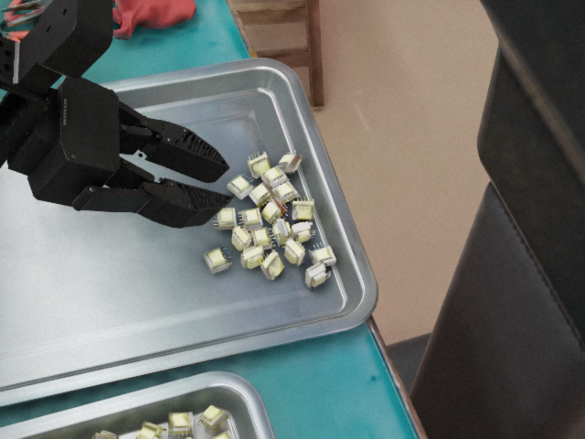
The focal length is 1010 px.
> Can you tell how far the tray pile transformer @ (x=228, y=218) is from the camera? Tell me briefly.
Around 0.83 m.
> Between the wooden stool @ (x=306, y=51) and point (x=509, y=283), which is nearer the lens? Answer in a sentence.
The nearer one is point (x=509, y=283).
> How far into the scene is point (x=480, y=31), counting from the camera? Tell me briefly.
2.03 m.
> What's the camera depth reading for point (x=464, y=30)? Tell me briefly.
Estimated at 2.03 m.
> I need to know: is point (x=303, y=99) nearer the camera than point (x=432, y=102) is? Reply YES or NO.
YES.
